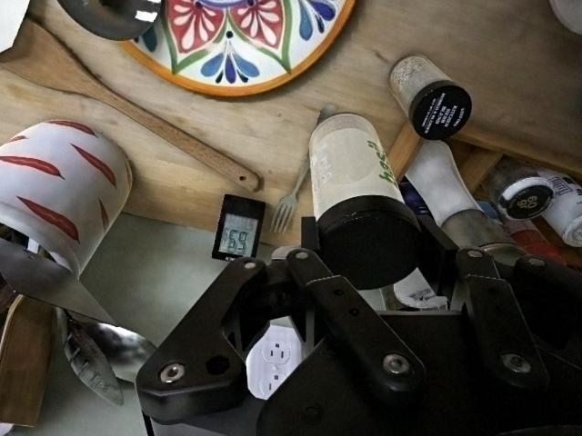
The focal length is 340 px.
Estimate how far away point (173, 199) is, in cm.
48.3
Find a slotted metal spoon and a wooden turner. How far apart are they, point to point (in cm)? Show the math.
Slotted metal spoon: at (73, 333), depth ~ 28.8 cm
Wooden turner: at (18, 390), depth ~ 25.1 cm
Difference in the image plane ~ 3.4 cm
Depth difference = 28.8 - 25.1 = 3.7 cm
Straight-line distance = sqrt(difference in the image plane**2 + depth difference**2) = sqrt(3.4**2 + 3.7**2) = 5.0 cm
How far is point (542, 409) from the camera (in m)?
0.069
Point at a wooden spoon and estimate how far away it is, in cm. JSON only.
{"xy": [43, 59], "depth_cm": 35.9}
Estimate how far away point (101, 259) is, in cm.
43.7
